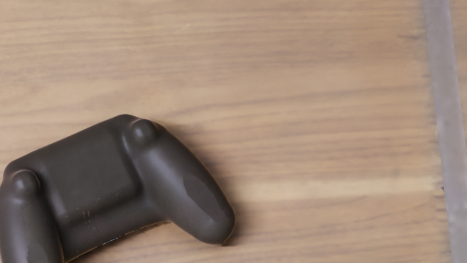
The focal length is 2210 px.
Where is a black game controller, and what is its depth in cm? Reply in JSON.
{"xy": [107, 192], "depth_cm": 146.6}
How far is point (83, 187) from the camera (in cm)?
146.3
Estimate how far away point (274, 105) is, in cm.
152.2
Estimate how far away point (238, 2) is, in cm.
154.4
